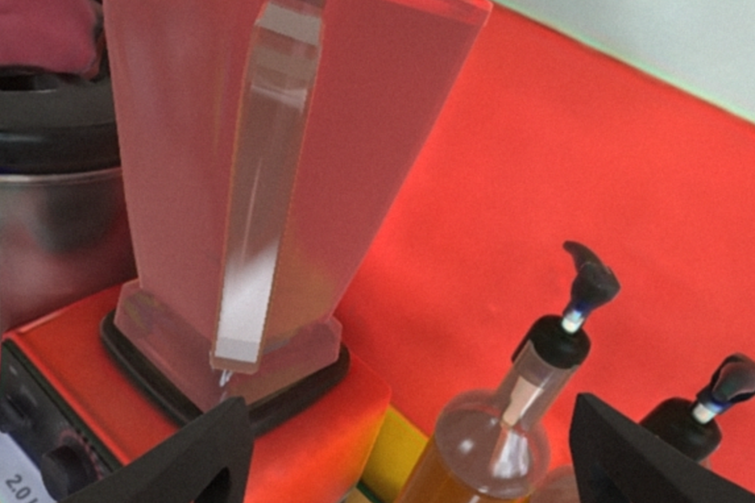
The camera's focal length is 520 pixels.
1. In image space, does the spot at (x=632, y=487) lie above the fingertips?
No.
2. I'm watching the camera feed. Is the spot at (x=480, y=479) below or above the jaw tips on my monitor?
The spot at (x=480, y=479) appears below the jaw tips in the camera image.
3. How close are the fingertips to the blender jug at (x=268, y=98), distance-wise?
96 millimeters away.
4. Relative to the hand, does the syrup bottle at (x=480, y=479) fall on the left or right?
The syrup bottle at (x=480, y=479)? right.
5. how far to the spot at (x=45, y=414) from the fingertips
About 286 millimeters straight-line.
